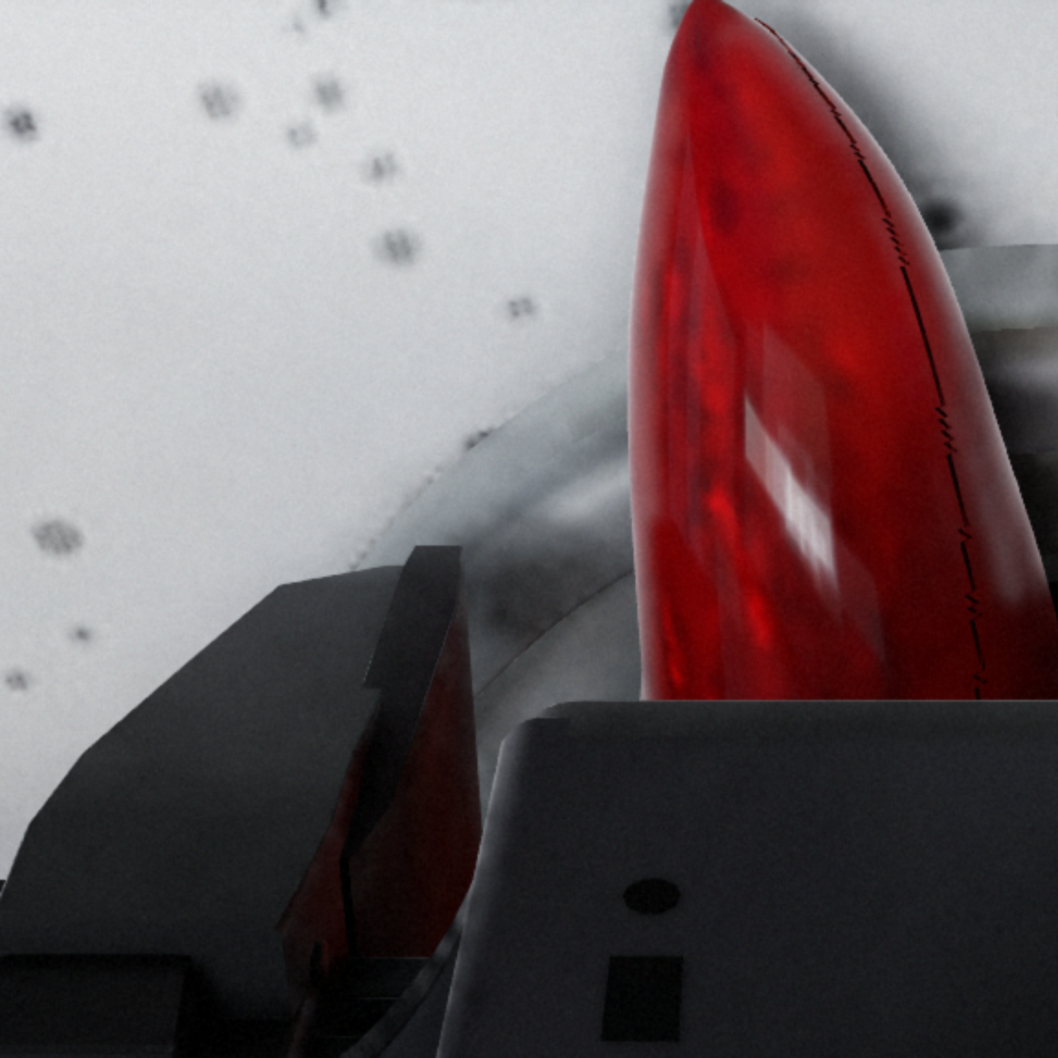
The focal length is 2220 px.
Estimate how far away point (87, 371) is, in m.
0.170
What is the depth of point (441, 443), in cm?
17.2
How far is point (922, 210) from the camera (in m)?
0.164
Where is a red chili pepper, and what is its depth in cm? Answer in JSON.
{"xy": [799, 349], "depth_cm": 13.0}
